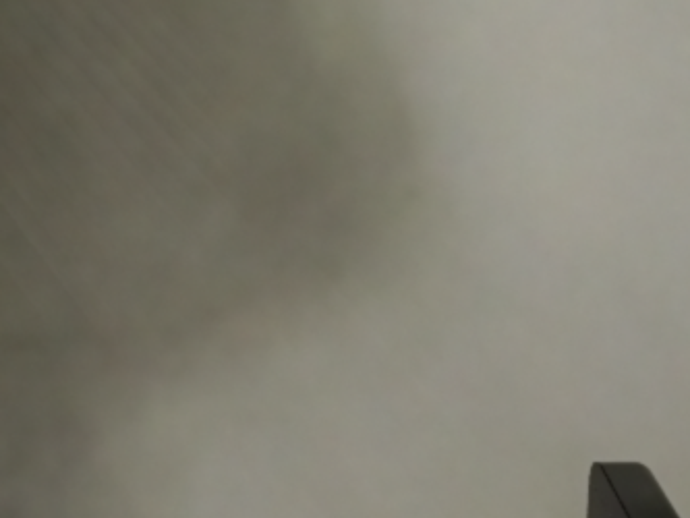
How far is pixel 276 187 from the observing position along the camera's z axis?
0.726ft

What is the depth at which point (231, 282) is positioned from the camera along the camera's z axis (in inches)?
8.92

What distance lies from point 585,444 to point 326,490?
0.193 ft

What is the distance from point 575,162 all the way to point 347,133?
0.049 m

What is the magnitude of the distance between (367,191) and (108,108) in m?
0.057

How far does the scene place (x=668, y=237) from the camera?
0.228 metres

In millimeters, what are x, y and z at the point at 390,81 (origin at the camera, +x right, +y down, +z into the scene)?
(9, -37, 216)

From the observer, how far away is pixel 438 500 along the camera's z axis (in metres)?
0.243

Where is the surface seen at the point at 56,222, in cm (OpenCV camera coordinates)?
(-6.1, -0.8, 22.1)

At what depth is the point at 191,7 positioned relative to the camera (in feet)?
0.690

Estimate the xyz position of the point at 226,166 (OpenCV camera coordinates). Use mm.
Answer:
(-25, -20, 220)

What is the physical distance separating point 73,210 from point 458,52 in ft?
0.288

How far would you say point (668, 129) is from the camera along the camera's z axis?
0.222 meters

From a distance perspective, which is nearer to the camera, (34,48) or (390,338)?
(34,48)

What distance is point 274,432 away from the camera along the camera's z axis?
0.236m

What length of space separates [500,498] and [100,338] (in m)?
0.096

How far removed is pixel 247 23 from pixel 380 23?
0.090 feet

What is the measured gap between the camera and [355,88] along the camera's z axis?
0.710ft

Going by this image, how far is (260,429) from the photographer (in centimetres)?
23.6
